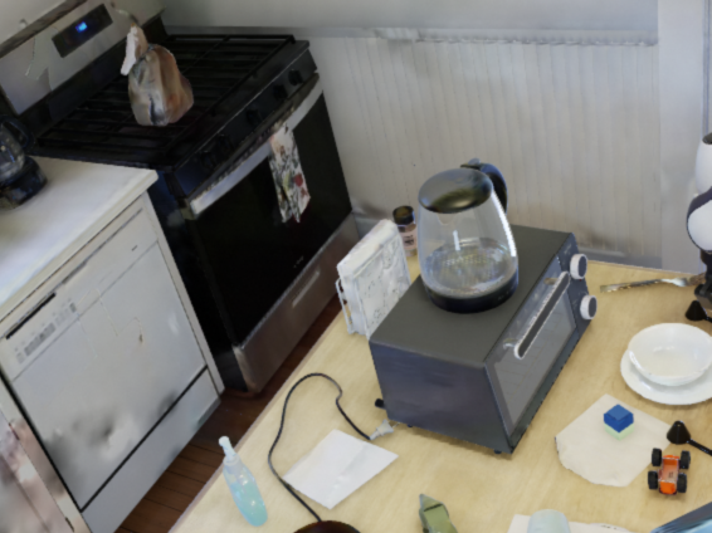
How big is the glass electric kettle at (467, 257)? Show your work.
True size: about 22.9 cm
Opposite edges: (454, 168), (476, 312)
Size in the image = sqrt((476 - 454)^2 + (312 - 168)^2) = 146 px
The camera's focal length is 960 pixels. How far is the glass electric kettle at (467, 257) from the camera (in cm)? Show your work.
Distance from the camera = focal length * true size / size in the image = 960 * 22.9 / 146 = 150.6 cm
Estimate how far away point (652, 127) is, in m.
2.738
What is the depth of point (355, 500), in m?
1.552
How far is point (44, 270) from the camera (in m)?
2.347
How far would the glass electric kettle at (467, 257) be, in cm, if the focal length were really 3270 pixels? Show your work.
Distance from the camera = focal length * true size / size in the image = 3270 * 22.9 / 146 = 512.9 cm
